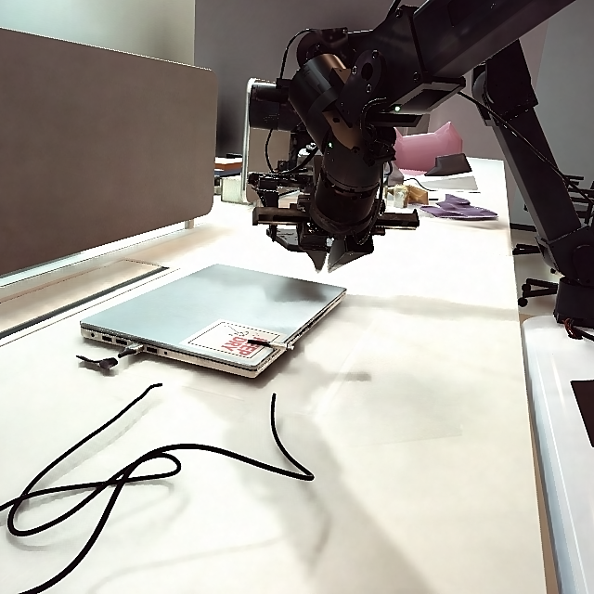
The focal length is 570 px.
Q: Does the black cable at pixel x=101, y=523 lie beyond 500 mm of the camera?
A. Yes B. No
A: B
Q: Does the small tub at pixel x=405, y=191 lie beyond 1000 mm of the camera?
A. Yes B. No
A: A
Q: Does the crumpled purple cloth at pixel x=456, y=208 lie beyond 800 mm of the camera?
A. Yes B. No
A: A
